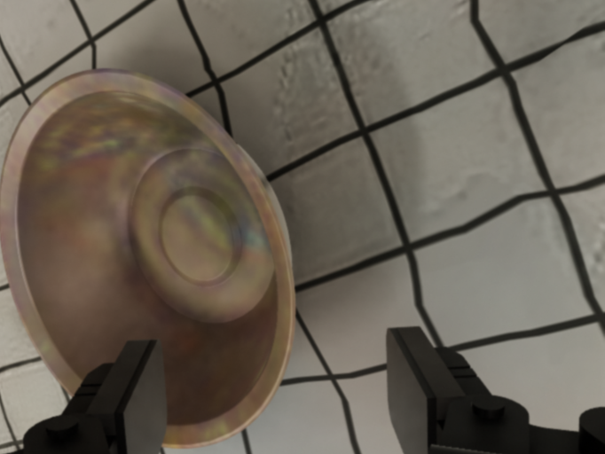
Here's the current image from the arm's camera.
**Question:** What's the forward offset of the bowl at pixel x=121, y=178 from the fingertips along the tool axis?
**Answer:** 13.5 cm

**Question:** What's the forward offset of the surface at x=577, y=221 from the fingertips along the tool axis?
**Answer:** 5.3 cm

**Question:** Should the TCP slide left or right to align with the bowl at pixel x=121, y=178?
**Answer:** left

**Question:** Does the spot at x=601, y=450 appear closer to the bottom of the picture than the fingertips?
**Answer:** yes

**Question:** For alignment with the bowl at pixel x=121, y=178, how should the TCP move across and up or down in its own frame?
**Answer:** 6.1 cm left / 2.6 cm up

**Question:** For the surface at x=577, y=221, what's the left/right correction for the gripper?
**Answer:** 8.7 cm right

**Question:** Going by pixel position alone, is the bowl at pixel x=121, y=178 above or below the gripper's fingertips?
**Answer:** above

